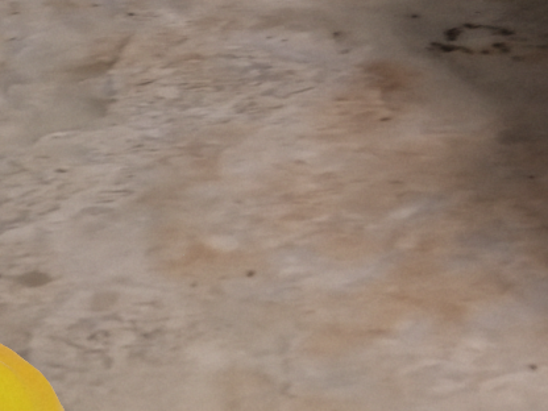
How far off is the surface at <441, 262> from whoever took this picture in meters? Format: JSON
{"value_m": 0.28}
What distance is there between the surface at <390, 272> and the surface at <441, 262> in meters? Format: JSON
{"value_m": 0.01}
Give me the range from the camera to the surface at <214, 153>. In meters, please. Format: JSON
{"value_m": 0.31}
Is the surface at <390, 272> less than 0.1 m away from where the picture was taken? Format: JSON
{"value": false}
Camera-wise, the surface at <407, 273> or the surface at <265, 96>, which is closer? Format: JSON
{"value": "surface at <407, 273>"}
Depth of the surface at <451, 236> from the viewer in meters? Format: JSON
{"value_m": 0.29}
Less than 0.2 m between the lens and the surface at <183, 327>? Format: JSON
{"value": false}
